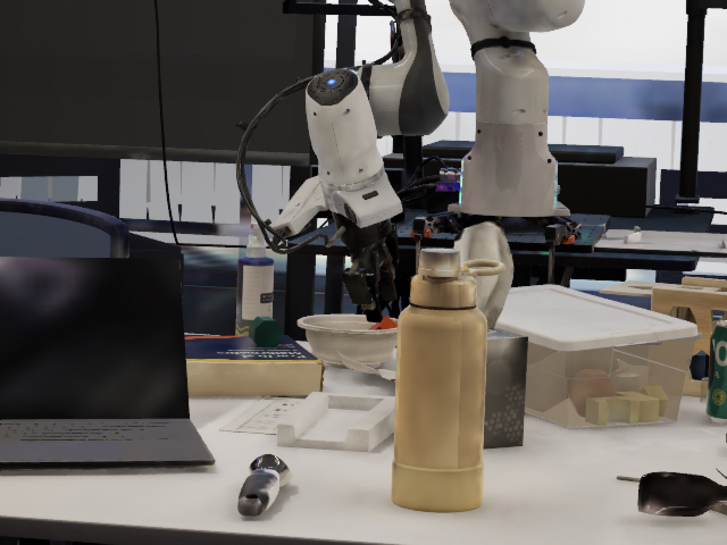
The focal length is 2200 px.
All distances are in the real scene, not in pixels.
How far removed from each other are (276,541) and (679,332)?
747 millimetres

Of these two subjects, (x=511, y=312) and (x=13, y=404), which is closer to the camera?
(x=13, y=404)

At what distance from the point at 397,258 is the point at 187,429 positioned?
0.627 metres

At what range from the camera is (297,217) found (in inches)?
115.04

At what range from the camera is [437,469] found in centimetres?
218.2

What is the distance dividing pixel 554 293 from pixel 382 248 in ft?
0.828

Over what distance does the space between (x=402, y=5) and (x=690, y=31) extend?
1126mm

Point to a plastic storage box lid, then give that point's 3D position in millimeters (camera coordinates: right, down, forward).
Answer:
(552, 304), at (242, 41, 2810)

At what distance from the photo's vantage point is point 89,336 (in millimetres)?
2592

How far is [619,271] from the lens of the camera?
325.9 centimetres

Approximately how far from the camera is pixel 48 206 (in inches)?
141.84

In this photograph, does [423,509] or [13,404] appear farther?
[13,404]

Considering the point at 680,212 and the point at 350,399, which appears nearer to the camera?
the point at 350,399

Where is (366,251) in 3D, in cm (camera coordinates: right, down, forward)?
(0.4, -2.8, 295.0)

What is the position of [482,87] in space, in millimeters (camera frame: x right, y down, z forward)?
(180, -280, 3330)

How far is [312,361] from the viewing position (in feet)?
9.162

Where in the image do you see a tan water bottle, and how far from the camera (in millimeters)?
[427, 477], 2183 millimeters

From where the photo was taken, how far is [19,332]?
2.579 metres

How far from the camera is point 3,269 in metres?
2.618
